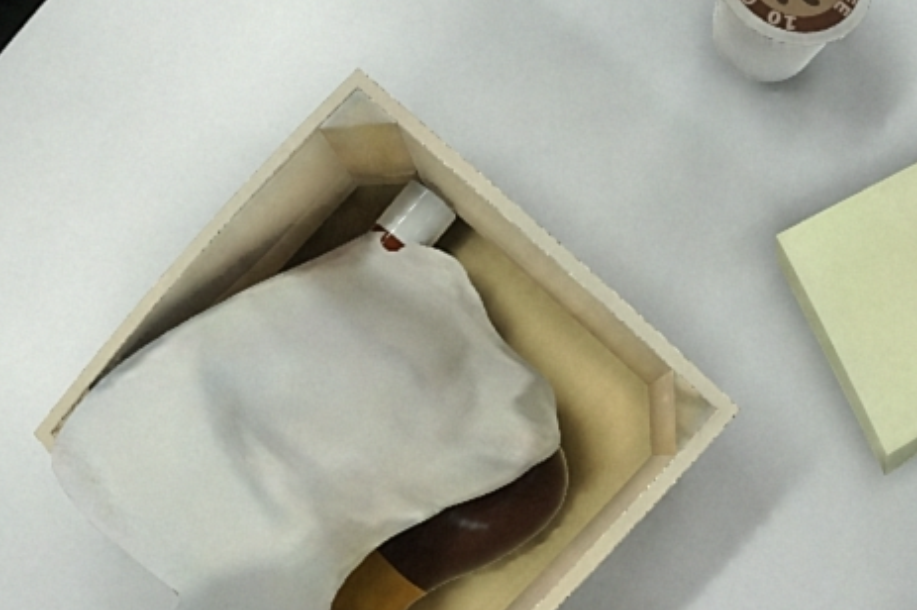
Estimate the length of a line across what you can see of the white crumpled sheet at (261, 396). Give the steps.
True size ~ 7.8 cm
Edges: (200, 313), (375, 548)
Apparent size = sqrt((375 - 200)**2 + (548 - 313)**2) = 293 px
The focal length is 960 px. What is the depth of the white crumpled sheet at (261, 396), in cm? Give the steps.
Depth = focal length * true size / apparent size = 960 * 7.8 / 293 = 25.6 cm
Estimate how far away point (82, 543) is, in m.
0.289
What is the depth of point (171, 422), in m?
0.231
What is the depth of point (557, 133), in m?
0.299
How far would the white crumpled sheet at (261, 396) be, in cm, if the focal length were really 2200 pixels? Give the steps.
Depth = focal length * true size / apparent size = 2200 * 7.8 / 293 = 58.6 cm
